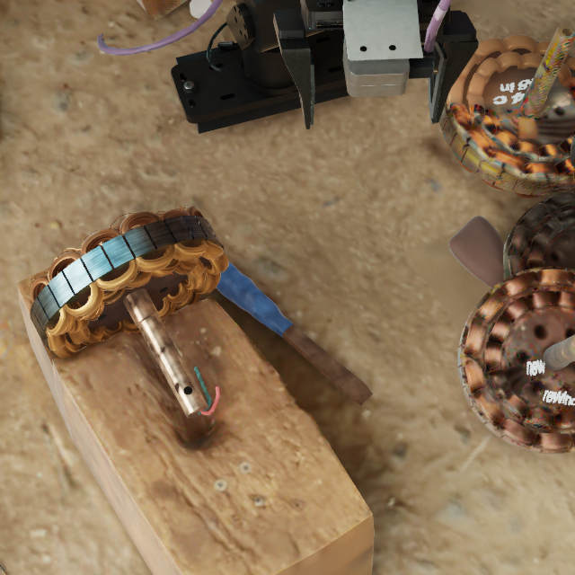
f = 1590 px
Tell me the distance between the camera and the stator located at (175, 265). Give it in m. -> 1.26
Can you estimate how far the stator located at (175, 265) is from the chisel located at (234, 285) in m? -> 0.20
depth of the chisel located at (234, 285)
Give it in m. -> 1.45
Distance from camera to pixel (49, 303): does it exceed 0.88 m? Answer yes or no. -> Yes
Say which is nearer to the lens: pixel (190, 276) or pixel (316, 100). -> pixel (190, 276)
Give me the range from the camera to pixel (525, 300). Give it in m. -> 1.37
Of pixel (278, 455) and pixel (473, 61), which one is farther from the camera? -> pixel (473, 61)
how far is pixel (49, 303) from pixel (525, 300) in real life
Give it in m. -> 0.41
